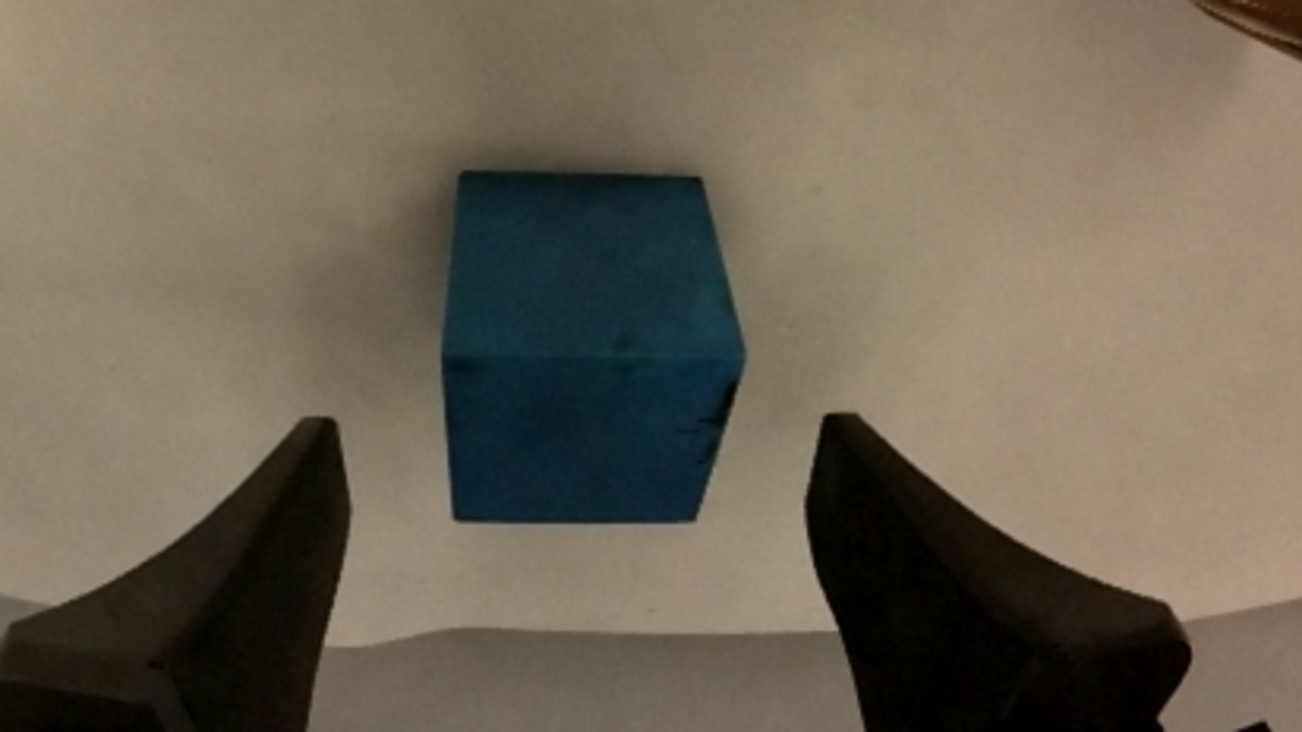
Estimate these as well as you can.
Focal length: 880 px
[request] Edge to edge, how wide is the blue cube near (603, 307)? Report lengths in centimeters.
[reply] 4.8 cm.
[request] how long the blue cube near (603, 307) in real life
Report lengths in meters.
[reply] 0.068 m.
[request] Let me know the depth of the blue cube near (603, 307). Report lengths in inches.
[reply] 5.7 in.
